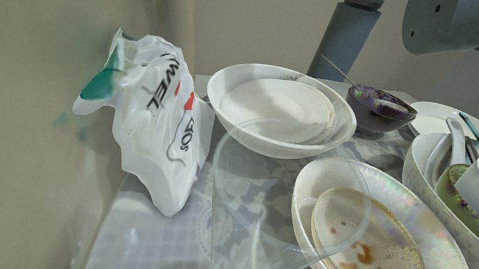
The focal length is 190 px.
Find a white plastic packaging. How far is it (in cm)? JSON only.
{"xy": [157, 116], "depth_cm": 17.8}
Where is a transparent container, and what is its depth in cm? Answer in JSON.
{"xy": [295, 172], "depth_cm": 13.3}
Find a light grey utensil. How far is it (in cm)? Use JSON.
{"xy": [458, 155], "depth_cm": 25.4}
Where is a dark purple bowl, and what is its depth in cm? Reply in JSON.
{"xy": [362, 98], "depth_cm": 31.6}
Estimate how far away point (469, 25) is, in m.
0.100
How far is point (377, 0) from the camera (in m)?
0.630
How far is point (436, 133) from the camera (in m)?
0.265
